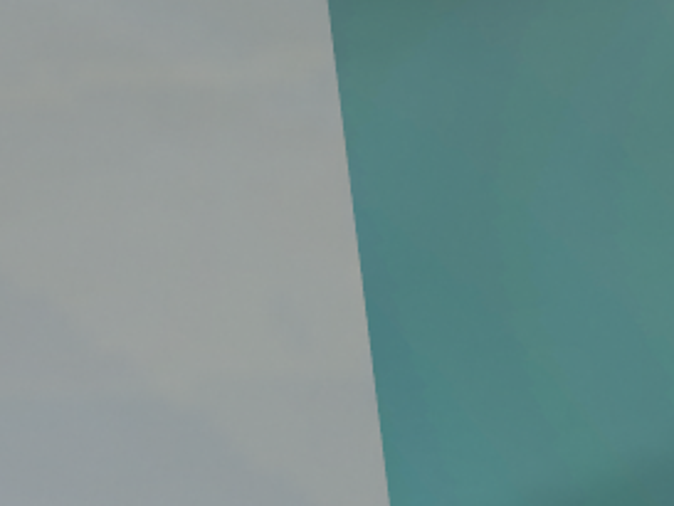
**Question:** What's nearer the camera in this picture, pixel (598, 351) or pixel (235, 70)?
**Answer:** pixel (235, 70)

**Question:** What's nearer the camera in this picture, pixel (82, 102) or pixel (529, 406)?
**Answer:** pixel (82, 102)

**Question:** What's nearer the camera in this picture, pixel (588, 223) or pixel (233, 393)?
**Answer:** pixel (233, 393)

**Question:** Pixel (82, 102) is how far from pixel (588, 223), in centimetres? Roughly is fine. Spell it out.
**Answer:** thirty-three centimetres

